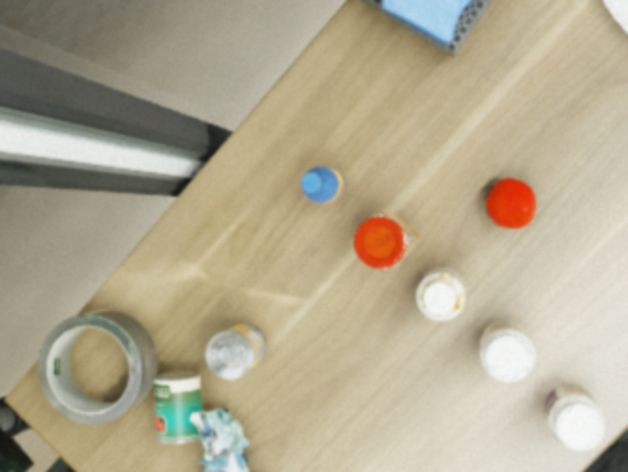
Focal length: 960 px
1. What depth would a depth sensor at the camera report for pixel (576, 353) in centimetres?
87.6 cm or so.
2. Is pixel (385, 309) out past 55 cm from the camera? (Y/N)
Y
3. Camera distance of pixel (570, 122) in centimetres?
Close to 87.2 cm.
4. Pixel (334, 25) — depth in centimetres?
Approximately 90.4 cm.
